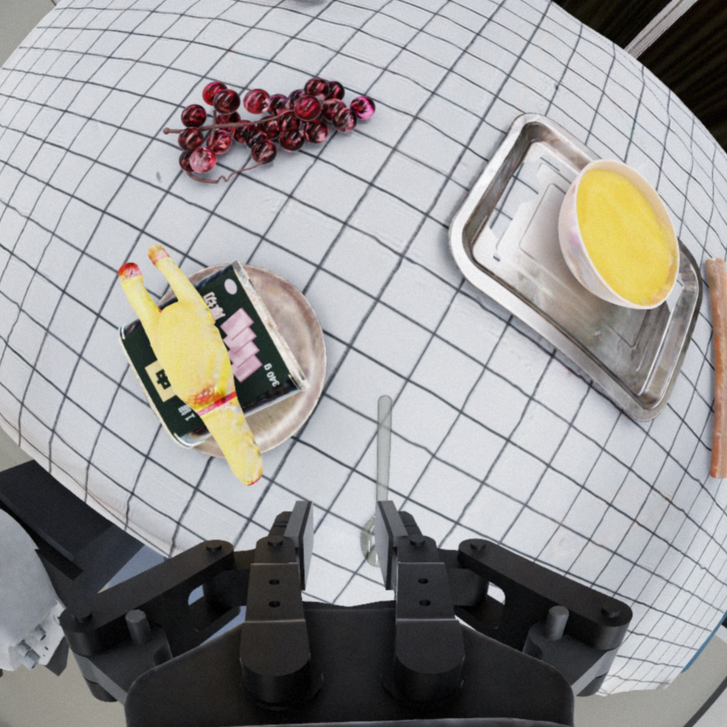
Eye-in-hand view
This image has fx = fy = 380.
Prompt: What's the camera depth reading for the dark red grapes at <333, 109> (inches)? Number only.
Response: 9.4

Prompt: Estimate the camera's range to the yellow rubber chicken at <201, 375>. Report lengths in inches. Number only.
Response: 7.1

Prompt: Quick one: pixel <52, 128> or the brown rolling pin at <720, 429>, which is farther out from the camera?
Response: brown rolling pin at <720, 429>

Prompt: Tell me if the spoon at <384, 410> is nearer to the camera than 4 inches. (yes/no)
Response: no

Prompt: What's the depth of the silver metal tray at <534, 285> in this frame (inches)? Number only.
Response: 10.7

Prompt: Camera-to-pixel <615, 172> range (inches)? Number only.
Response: 9.1

